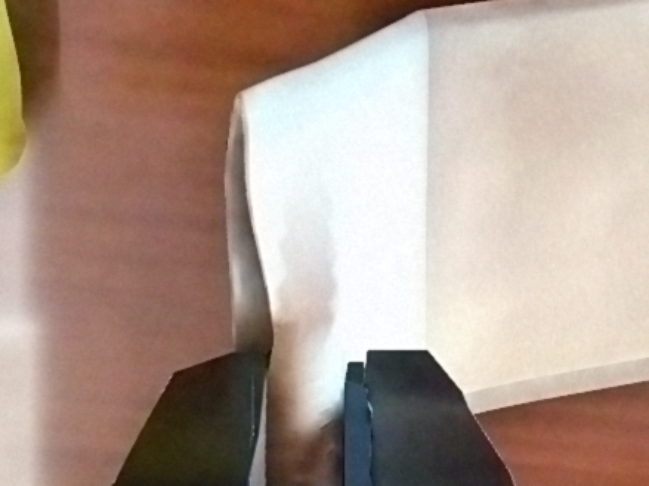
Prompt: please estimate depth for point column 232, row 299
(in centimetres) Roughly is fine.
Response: It's about 15 cm away.

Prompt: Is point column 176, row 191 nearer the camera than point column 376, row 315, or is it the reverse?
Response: Should be point column 376, row 315.

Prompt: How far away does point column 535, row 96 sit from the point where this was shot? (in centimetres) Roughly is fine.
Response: Approximately 19 cm.

